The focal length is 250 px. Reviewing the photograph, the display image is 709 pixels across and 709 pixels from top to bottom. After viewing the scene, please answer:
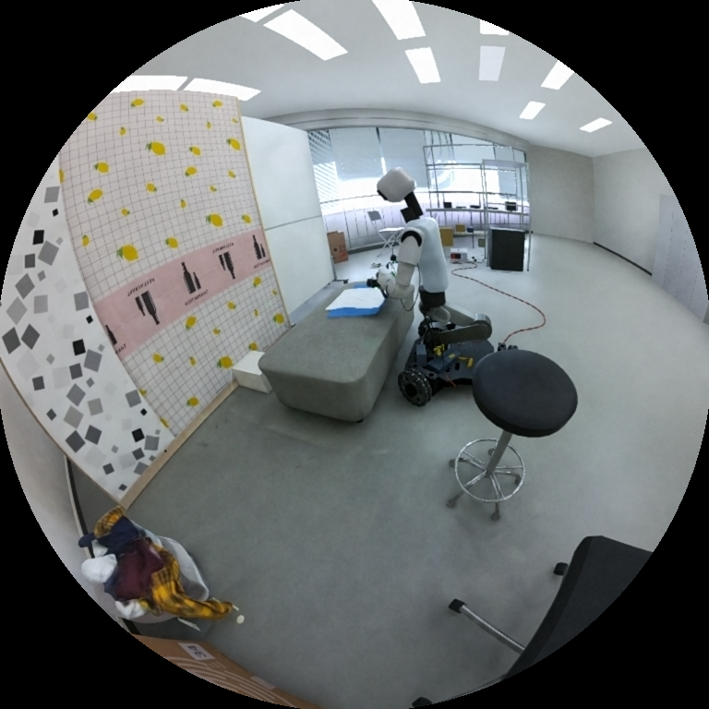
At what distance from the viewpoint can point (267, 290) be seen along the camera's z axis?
1.68 meters

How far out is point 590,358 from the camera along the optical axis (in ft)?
3.67

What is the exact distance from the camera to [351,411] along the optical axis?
3.366 feet

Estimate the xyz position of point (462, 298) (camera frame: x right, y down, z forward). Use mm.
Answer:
(1005, -518, 2100)

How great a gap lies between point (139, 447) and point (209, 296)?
0.93 metres

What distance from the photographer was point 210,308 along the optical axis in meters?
1.27

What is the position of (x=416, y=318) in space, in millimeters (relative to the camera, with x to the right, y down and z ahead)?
(495, -290, 1907)

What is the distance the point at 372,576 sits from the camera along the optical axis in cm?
55.6

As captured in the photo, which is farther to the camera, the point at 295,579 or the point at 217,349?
the point at 217,349

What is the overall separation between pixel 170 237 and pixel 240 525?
1.39 meters

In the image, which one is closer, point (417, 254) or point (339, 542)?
point (339, 542)

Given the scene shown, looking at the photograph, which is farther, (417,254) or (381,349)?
(381,349)

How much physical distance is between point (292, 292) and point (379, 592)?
2223 millimetres

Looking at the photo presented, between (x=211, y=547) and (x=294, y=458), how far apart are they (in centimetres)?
55.5

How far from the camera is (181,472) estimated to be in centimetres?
96.2

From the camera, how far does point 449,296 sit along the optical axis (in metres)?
2.17

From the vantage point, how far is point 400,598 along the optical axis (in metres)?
0.48
